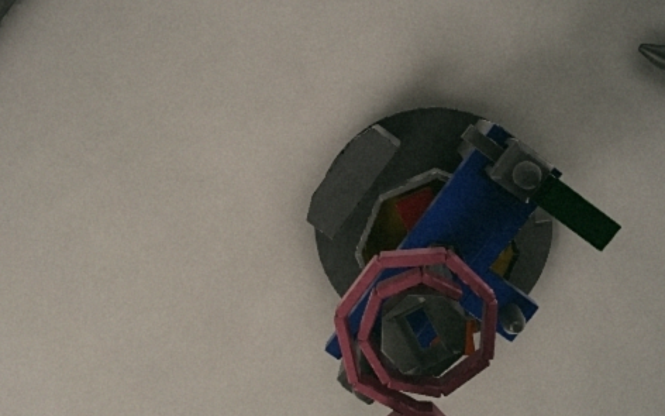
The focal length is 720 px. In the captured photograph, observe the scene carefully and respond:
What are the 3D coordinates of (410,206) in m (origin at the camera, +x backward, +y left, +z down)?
(-0.166, -0.018, 0.000)

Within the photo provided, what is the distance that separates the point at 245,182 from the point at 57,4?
0.233 ft

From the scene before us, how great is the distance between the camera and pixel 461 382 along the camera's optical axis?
112 mm

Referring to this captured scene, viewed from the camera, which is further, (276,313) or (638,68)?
(276,313)

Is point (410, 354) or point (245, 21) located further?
point (245, 21)

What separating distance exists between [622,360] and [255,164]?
0.12 meters

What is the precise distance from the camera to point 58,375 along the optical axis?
0.720 ft

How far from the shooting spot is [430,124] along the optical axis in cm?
19.2

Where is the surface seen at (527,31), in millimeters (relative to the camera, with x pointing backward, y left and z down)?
(-190, -53, -47)

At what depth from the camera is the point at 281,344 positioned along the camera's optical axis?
21.1 cm

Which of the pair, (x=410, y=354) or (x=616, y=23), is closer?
(x=410, y=354)

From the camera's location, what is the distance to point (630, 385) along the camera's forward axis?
0.663 feet

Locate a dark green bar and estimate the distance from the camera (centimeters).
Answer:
(578, 217), 13.6 centimeters

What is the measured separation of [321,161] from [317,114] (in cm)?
1.3

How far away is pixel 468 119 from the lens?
0.19 meters

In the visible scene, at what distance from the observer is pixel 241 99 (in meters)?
0.20

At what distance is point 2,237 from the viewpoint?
215mm

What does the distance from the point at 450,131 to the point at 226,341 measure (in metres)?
0.09
